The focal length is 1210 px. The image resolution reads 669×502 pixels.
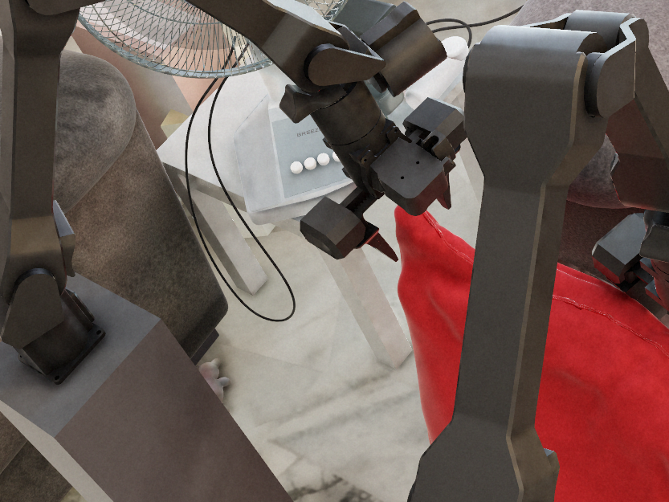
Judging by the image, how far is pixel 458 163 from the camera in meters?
2.03

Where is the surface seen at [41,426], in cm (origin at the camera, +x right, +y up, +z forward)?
(-25.5, -15.3, 105.3)

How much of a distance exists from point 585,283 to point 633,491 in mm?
190

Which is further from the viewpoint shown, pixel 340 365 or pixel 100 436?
pixel 340 365

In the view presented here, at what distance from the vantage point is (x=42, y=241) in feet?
3.27

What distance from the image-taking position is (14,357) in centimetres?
112.1

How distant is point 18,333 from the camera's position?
1.02m

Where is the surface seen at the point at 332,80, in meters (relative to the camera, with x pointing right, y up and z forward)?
(-0.001, 0.145, 1.031)

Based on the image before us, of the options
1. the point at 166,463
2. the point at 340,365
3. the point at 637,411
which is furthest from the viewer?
the point at 340,365

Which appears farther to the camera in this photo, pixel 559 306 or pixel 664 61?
pixel 664 61

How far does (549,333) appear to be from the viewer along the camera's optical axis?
3.600 ft

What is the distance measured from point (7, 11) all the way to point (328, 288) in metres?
1.12

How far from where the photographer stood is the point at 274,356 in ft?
6.21

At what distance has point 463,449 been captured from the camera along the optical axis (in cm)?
71.3

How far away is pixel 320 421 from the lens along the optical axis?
178.1 cm

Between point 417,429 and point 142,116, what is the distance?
0.73 m

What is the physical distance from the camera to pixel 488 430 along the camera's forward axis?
706 mm

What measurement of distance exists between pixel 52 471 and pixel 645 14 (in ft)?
3.35

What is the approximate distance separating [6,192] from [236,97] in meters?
0.86

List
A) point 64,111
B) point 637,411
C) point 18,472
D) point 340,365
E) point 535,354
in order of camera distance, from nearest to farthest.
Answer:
point 535,354, point 637,411, point 64,111, point 18,472, point 340,365

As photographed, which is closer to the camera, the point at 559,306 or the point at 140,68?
the point at 559,306

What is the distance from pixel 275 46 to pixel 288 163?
0.56 meters

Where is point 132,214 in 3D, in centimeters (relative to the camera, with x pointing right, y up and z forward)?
(-27.7, 5.1, 166.4)
